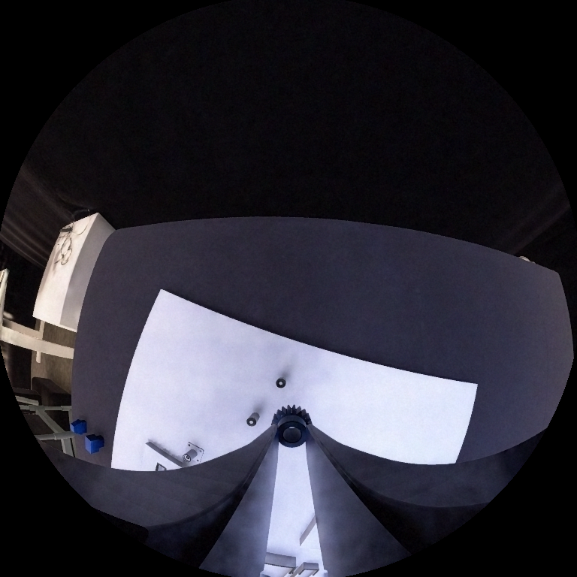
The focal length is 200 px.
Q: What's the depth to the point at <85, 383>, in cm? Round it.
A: I'd estimate 15 cm.
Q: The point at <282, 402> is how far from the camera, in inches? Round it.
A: It's roughly 6 in from the lens.
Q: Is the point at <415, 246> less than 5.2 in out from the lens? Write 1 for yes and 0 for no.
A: 0
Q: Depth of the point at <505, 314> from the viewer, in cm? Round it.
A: The depth is 18 cm.
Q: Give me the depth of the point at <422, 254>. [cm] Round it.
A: About 22 cm from the camera.
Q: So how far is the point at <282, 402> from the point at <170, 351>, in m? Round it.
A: I'd say 0.12 m.
